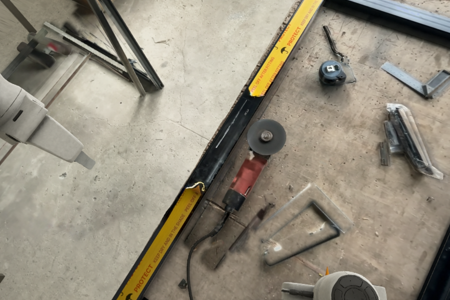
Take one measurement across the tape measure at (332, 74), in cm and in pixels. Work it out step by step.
Physical span: about 7.4 cm
Opposite edges: (326, 61), (336, 84)
Span in the image = sqrt((336 - 326)^2 + (84 - 61)^2) = 25 px
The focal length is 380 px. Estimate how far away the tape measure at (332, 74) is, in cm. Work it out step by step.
Distance from the camera = focal length * physical span / span in the image = 380 * 7.4 / 25 = 112.5 cm
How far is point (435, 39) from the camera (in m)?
1.110
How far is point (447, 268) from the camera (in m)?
0.861
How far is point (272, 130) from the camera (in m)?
1.012
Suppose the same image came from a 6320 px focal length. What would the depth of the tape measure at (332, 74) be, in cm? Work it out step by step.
Distance from the camera = focal length * physical span / span in the image = 6320 * 7.4 / 25 = 1870.7 cm
